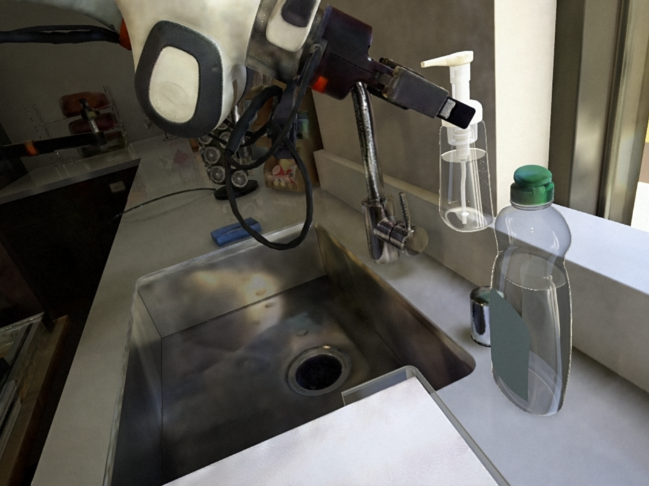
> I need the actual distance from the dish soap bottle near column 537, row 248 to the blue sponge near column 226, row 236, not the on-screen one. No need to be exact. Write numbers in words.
seventy centimetres
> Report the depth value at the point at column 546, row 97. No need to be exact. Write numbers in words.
forty-seven centimetres
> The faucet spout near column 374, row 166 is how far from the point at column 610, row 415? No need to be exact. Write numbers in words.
forty-one centimetres
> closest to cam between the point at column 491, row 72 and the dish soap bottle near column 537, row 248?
the dish soap bottle near column 537, row 248
